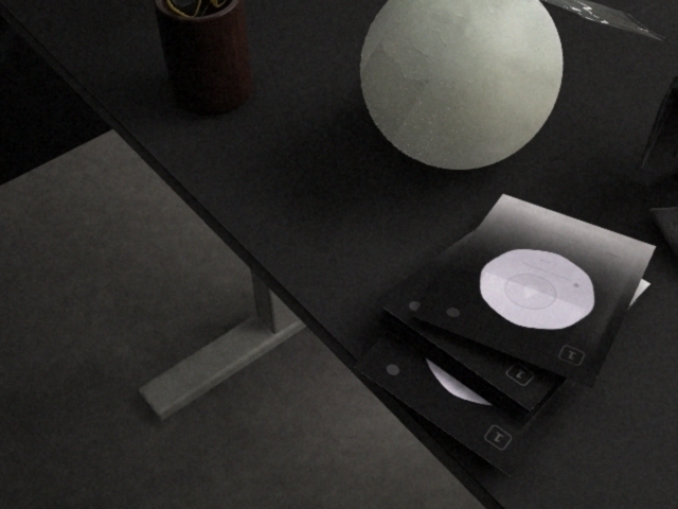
1. Estimate the camera's range to the packet at 546,303. (in m)
0.710
2. Which one is less deep in the scene, the spot at 257,284 or the cup at 198,71?
cup at 198,71
3. From this vantage point, how far off is the spot at 121,283? (in m)
1.832
4. The cup at 198,71 is how far from the packet at 546,303? (in m)
0.372
5. Estimate how far from the lens the spot at 25,9 is. (in m)
1.019
6. What is the Euclidean distance between the spot at 20,216 and the spot at 297,104? (in m)
1.202
